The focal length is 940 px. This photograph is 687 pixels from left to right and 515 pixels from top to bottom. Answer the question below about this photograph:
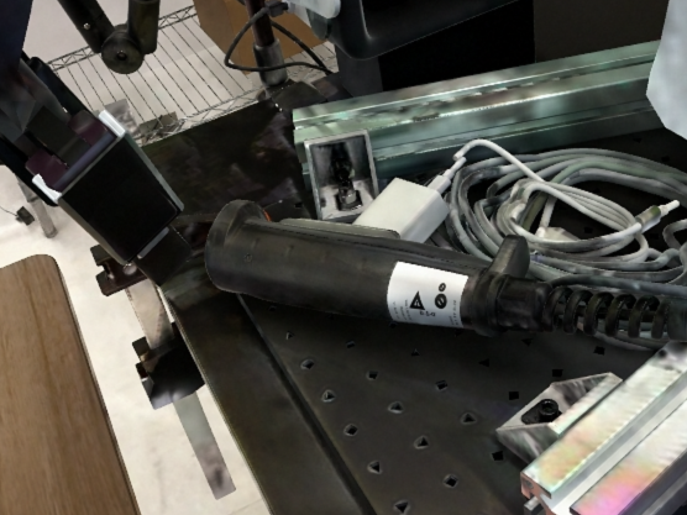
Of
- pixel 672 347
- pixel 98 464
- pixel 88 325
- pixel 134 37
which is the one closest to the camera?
pixel 672 347

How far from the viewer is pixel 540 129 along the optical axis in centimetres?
58.9

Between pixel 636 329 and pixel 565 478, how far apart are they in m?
0.08

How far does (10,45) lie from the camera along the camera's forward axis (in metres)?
0.29

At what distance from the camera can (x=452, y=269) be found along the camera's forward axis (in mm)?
455

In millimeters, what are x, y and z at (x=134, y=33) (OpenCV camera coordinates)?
(-155, -165, 694)

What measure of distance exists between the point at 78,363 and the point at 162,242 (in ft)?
0.66

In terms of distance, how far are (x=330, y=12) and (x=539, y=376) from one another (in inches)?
8.84

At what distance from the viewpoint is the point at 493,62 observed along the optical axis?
64.3cm

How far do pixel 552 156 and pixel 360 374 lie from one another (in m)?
0.19

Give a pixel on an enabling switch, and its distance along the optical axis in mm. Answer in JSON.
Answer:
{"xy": [242, 243], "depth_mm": 511}

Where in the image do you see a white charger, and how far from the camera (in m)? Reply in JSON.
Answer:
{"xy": [398, 214], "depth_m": 0.527}

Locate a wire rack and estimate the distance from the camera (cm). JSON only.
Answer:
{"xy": [227, 12], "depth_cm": 182.5}

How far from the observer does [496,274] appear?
17.49 inches

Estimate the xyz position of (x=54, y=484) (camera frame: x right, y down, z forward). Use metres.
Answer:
(-0.149, 0.118, 0.486)

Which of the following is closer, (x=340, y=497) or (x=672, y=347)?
(x=672, y=347)

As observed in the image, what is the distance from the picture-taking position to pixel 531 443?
0.41 meters

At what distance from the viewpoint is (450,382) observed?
1.543ft

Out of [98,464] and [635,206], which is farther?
[635,206]

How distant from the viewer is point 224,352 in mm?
528
